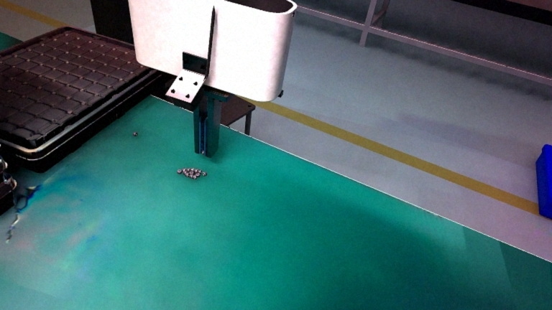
How far back from the lens is the black tray @ x=26, y=119? Use cm.
Answer:
45.2 cm
I'm trying to figure out if pixel x=151, y=182 or pixel x=364, y=77 is closer to the camera. Which?
Answer:
pixel x=151, y=182
What depth would a depth sensor at the camera report for pixel x=141, y=112? Use cm.
Answer:
55.2 cm
Need to know the nearer one: pixel x=45, y=117 or pixel x=97, y=242.
Answer:
pixel x=97, y=242
depth from camera for pixel x=309, y=204
Use cm.
Answer:
44.9 cm
Camera distance of pixel x=331, y=239? Use cm.
Answer:
41.3 cm
